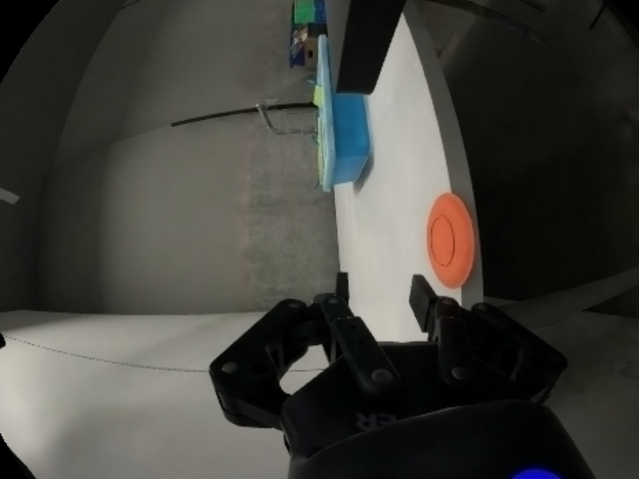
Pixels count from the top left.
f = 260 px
Input: gripper has to go right for the light blue toy sink at (331, 152)?
Output: no
Input: Shift needed to aim at point (347, 158), excluding any forward motion in centimeters?
Output: 1.5 left, then 9.8 up
Input: Do we move right or left to line up with the orange plate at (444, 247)?
Output: right
Input: how far forward must the claw go to be level with the light blue toy sink at (331, 152)
In centimeters, please. Just the number.
Output: 38.6
